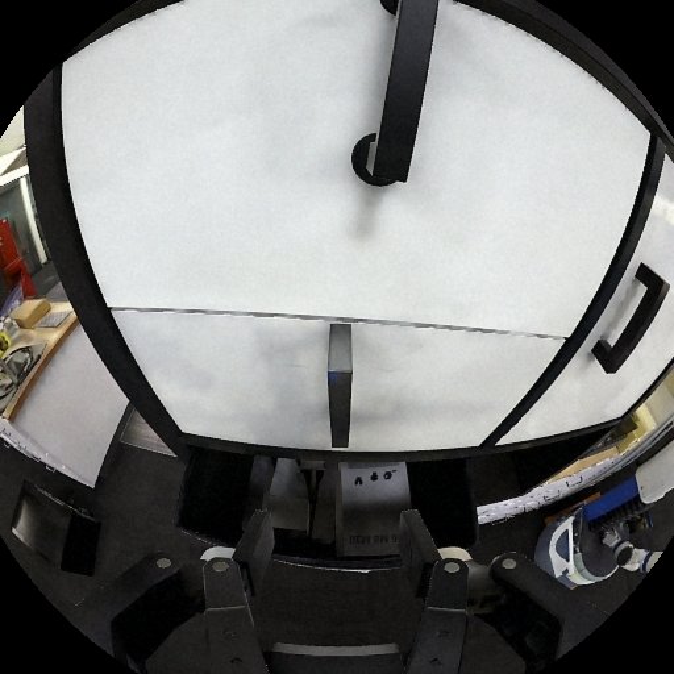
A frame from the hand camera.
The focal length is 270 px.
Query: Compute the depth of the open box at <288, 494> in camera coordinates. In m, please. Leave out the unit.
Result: 0.378
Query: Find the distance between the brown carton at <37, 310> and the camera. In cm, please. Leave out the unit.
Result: 84.0
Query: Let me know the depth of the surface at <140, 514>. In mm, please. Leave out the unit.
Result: 1006
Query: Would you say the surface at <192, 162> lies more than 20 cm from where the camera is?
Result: No
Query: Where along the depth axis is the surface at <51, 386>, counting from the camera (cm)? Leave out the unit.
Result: 76.7
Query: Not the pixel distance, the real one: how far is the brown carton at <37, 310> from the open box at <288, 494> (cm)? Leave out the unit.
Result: 174.8
